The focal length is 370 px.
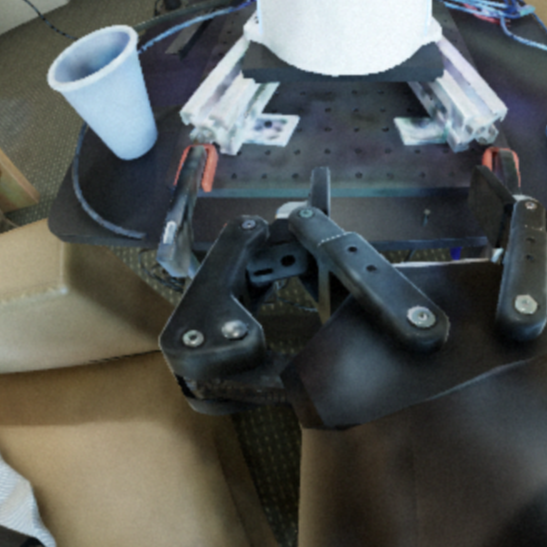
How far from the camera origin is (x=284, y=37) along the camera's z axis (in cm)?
25.1

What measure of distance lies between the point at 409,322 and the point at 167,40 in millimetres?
505

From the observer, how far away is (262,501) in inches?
31.31

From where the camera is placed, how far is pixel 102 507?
1.527 feet

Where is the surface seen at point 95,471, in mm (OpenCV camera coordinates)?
(-280, 324, 493)

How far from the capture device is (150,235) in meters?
0.300

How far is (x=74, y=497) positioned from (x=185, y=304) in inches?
23.96

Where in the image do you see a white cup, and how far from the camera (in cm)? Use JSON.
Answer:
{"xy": [115, 115], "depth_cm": 27.6}

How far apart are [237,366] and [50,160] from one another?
5.384 feet

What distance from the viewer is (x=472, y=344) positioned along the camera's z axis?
7.3 cm

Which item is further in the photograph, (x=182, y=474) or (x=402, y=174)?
(x=182, y=474)

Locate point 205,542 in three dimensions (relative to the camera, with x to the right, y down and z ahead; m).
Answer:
(-0.115, 0.413, 0.463)

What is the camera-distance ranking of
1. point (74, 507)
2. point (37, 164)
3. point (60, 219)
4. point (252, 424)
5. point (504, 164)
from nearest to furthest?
point (504, 164)
point (60, 219)
point (74, 507)
point (252, 424)
point (37, 164)

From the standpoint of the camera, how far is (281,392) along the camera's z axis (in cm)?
8.2

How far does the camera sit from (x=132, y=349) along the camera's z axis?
569 mm

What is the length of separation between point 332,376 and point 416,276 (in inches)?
1.51

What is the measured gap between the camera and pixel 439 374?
0.069 metres

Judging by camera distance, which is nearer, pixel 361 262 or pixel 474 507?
pixel 474 507
